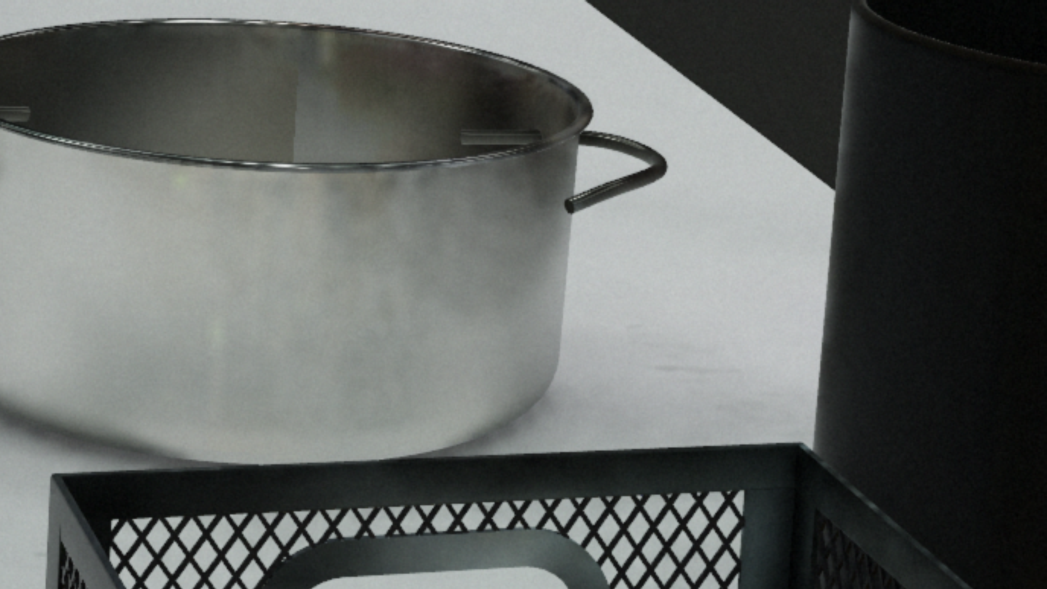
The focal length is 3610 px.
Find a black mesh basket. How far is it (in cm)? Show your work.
Pixel: (76, 565)
Opposite edges: (45, 585), (967, 585)
Size in the image = 967 - 45 = 922 px
Actual size: about 10.9 cm
Distance from the camera = focal length * actual size / size in the image = 3610 * 10.9 / 922 = 42.7 cm
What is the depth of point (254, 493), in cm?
44.4
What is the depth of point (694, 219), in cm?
80.9
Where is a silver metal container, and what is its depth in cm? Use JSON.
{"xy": [168, 251], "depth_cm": 60.8}
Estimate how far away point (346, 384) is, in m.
0.617
